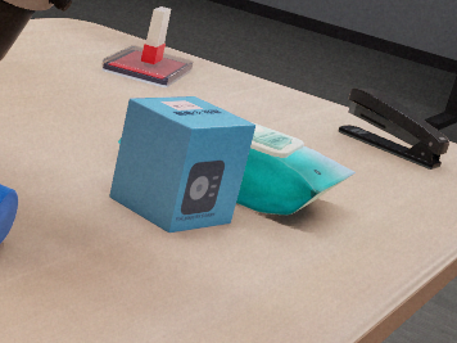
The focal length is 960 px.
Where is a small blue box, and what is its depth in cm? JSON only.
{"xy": [190, 184], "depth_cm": 70.2}
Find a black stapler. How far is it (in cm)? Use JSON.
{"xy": [402, 121], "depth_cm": 102.9}
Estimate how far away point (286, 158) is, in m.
0.79
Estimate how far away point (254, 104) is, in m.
1.13
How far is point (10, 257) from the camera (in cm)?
62.1
